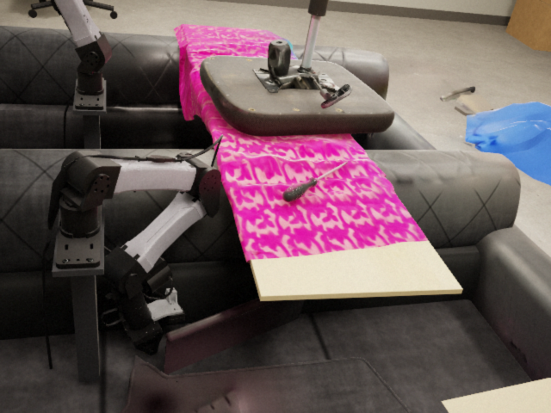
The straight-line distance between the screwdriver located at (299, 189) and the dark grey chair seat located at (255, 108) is 1.0 ft.
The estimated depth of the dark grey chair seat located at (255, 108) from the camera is 4.6 ft.
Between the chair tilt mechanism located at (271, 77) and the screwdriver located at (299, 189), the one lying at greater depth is the chair tilt mechanism.
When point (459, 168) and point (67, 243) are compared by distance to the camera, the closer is point (67, 243).
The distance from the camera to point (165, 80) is 6.6 ft.
